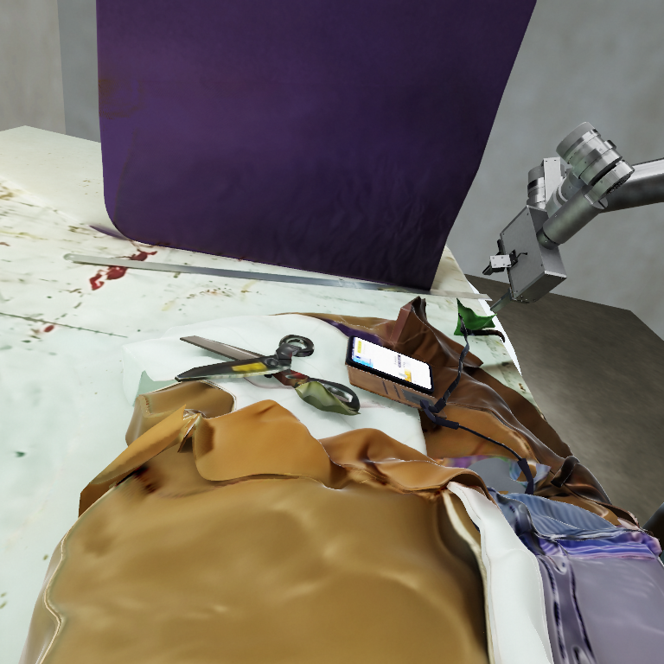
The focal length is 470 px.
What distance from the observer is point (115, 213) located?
1.059 metres

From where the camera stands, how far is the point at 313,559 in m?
0.319

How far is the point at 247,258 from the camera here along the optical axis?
3.759 feet

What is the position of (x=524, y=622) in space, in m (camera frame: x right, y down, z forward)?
(0.111, 0.168, 0.272)

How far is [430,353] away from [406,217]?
38.9 cm

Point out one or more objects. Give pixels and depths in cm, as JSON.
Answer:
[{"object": "metal ruler", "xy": [262, 275], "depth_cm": 109.7}, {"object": "smartphone", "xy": [389, 373], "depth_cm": 80.8}, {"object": "black scissors", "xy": [268, 366], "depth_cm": 65.0}]

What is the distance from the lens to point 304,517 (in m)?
0.348

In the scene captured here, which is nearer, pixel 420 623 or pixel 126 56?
pixel 420 623

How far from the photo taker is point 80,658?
26.4 centimetres

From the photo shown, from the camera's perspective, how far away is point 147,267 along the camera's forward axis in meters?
1.006

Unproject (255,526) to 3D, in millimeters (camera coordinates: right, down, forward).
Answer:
(-57, 145, 351)

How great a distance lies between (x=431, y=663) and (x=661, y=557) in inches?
17.62

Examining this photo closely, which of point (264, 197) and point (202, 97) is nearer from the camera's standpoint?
point (202, 97)

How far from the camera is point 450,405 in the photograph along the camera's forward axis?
2.543 ft

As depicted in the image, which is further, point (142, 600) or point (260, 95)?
point (260, 95)

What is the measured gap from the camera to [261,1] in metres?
0.875

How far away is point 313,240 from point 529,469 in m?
0.728

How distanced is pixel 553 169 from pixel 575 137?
298 mm
